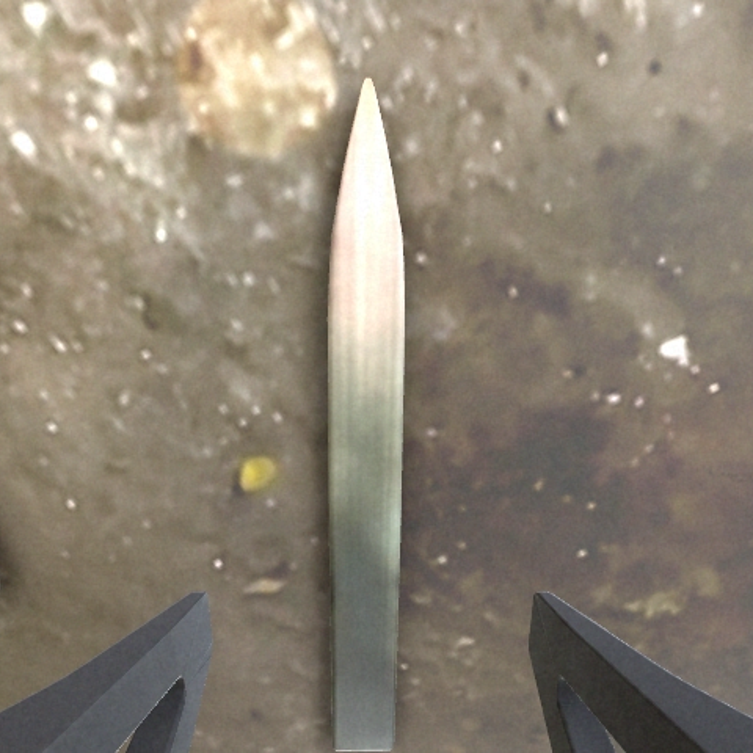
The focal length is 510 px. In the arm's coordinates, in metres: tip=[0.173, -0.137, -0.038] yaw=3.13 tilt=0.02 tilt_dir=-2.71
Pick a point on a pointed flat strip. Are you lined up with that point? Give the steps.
Pointed flat strip: at (361, 207)
Spot straight below the gripper: (366, 479)
Offset right in the picture: about -0.001 m
Offset up in the picture: about 0.079 m
Picture right, in the arm's axes = (cos(yaw), sin(yaw)) = (cos(3.13), sin(3.13)) = (-1.000, 0.012)
Picture up, in the arm's axes = (-sin(yaw), cos(yaw)) = (-0.012, -1.000)
Move = offset right * picture right + offset up * picture up = -0.001 * (-1.000, 0.012) + 0.079 * (-0.012, -1.000) = (0.000, -0.079) m
Target = tip + move = (0.173, -0.137) + (0.000, -0.079) = (0.173, -0.216) m
Distance to move = sqrt(0.000^2 + (-0.079)^2) = 0.079 m
Lined up (within 0.02 m)? 0.079 >= 0.02, so no
